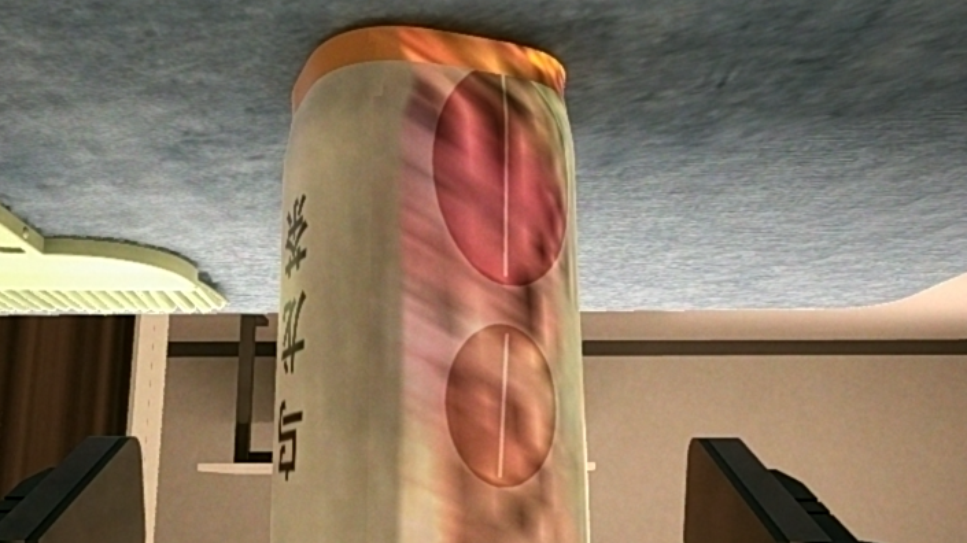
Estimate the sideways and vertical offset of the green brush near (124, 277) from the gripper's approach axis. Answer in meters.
0.132 m left, 0.015 m down.
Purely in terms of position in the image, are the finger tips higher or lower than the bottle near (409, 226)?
Lower.
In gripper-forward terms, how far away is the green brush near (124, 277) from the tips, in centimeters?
25.3 cm.
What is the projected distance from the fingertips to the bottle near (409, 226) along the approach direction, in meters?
0.041 m.
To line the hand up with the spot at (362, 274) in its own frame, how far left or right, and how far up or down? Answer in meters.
0.011 m left, 0.027 m up.
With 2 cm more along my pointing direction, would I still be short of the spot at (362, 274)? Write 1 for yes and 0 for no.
1
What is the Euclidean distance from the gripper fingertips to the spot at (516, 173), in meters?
0.073 m.
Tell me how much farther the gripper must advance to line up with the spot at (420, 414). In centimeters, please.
2.6 cm.
